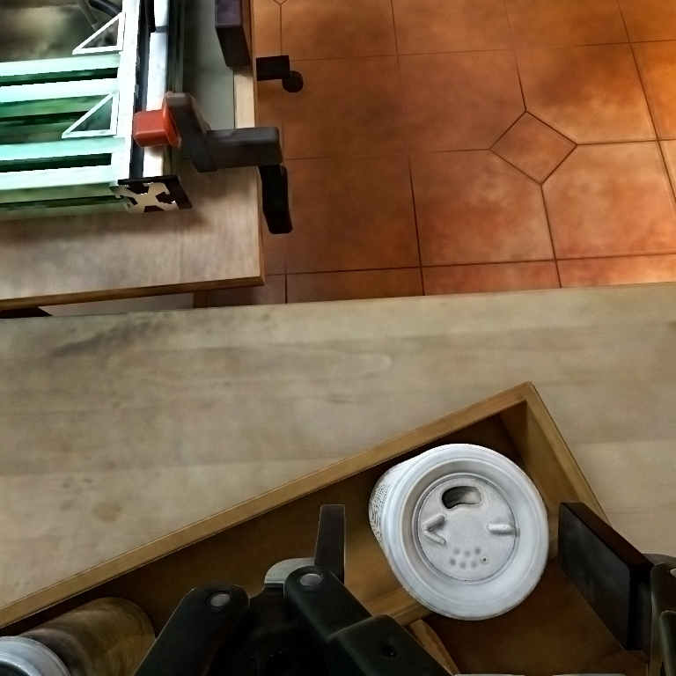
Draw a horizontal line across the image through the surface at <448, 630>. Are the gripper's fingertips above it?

Yes.

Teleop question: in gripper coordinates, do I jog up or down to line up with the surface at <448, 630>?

In the end effector's frame, the vertical direction toward the surface at <448, 630> is down.

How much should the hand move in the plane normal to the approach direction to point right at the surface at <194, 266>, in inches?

The sideways and vertical offset from the gripper's axis to the surface at <194, 266> is 5.7 inches to the left and 3.7 inches up.

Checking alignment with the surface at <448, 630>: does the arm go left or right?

Looks like right.

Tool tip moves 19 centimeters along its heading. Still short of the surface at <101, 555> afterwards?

no

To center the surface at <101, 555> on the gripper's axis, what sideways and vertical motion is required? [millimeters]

It's 160 millimeters to the left and 63 millimeters down in the gripper's frame.

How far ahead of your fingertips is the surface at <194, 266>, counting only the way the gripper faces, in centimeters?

Around 21.3 centimeters forward.

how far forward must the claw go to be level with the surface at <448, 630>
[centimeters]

That'd be 6.7 centimeters.

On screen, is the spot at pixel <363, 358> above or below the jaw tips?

The spot at pixel <363, 358> appears above the jaw tips in the image.

